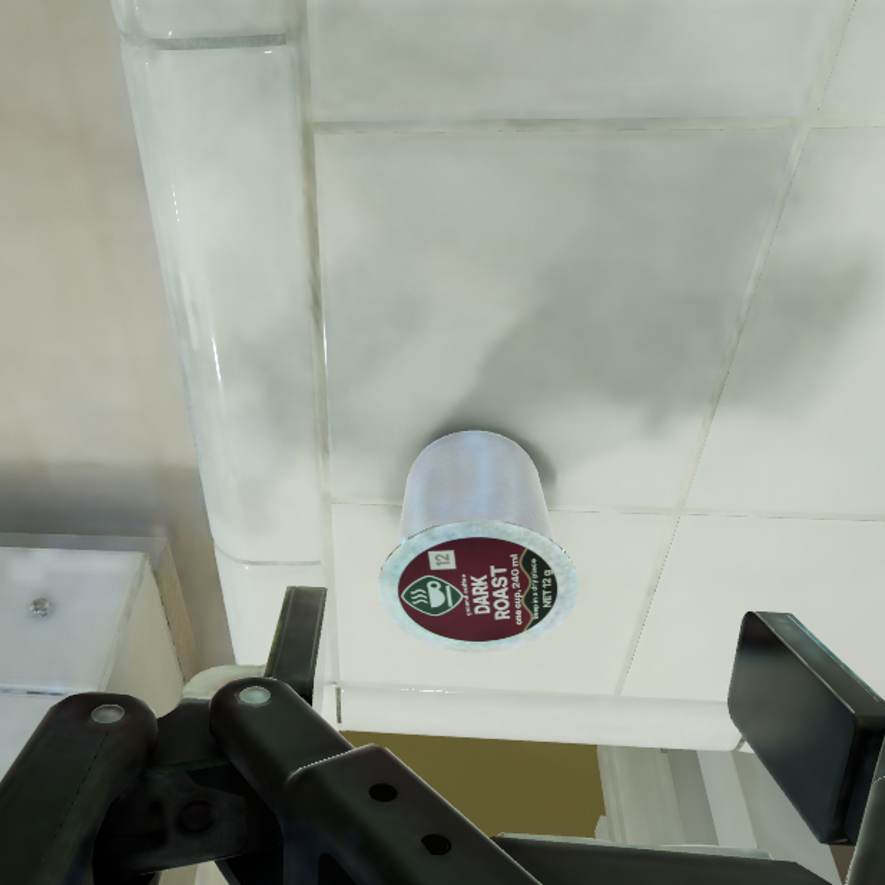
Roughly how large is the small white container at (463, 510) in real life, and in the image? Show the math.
Actual span ≈ 5.9 cm
Opposite edges: (424, 449), (503, 650)
Span in the image = √((503 − 424)² + (650 − 449)²) = 216 px
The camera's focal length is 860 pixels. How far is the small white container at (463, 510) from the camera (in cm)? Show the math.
Distance from the camera = focal length × actual span ÷ span in the image = 860 × 5.9 ÷ 216 = 23.5 cm
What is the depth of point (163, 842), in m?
0.11
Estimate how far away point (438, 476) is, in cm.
22.9
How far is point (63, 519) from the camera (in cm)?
164.9
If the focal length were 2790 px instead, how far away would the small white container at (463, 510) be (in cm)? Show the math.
Distance from the camera = focal length × actual span ÷ span in the image = 2790 × 5.9 ÷ 216 = 76.2 cm
